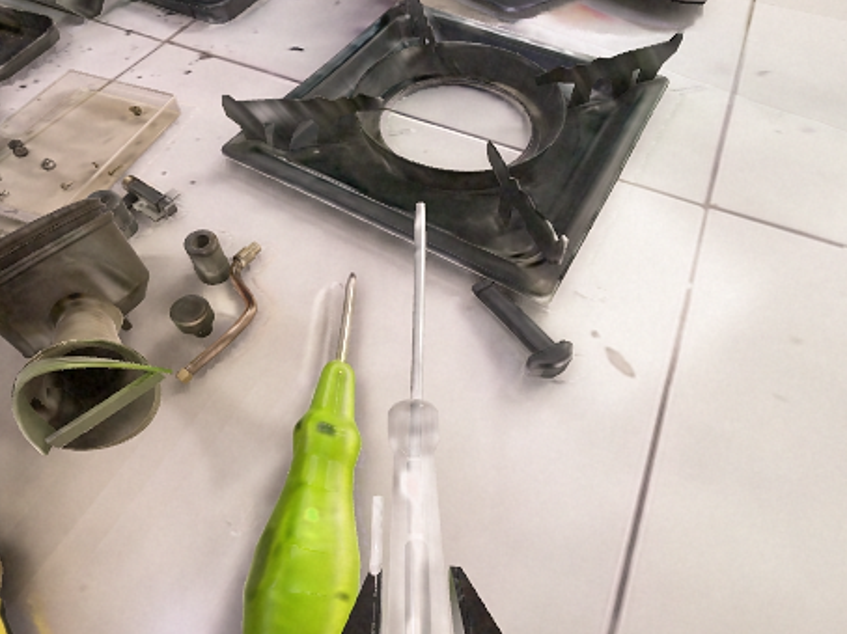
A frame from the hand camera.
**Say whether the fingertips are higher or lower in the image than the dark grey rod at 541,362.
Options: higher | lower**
lower

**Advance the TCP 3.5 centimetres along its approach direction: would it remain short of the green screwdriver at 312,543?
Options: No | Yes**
Yes

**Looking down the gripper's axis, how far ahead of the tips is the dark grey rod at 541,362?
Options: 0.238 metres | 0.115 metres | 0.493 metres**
0.115 metres

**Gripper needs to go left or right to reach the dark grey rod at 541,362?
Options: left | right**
right

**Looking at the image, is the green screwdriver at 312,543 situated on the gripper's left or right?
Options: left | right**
left

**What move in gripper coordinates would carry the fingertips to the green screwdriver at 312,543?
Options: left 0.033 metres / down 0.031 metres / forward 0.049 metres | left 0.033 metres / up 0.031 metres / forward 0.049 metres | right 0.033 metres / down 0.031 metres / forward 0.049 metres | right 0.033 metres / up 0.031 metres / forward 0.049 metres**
left 0.033 metres / down 0.031 metres / forward 0.049 metres

